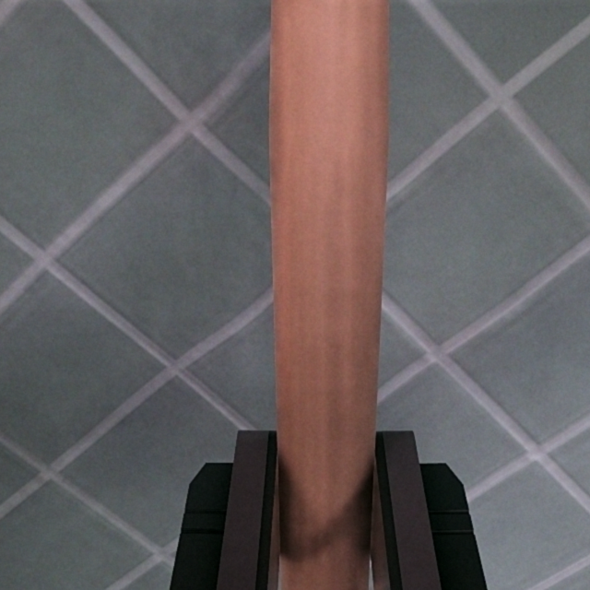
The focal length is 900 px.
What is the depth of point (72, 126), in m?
0.183
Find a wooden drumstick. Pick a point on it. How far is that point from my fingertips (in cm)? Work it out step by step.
Where the fingertips would meet: pixel (325, 501), depth: about 14.5 cm
Wooden drumstick: pixel (317, 499), depth: about 13.7 cm
Forward = object depth - fingertip depth = 13.7 - 14.5 = -0.8 cm
Right of the fingertips: about -0.1 cm
Down from the fingertips: about -0.2 cm
Total distance = sqrt(forward^2 + right^2 + down^2) = sqrt((-0.8)^2 + (-0.1)^2 + (-0.2)^2) = 0.8 cm
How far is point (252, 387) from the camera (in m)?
0.215
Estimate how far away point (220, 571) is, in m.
0.119
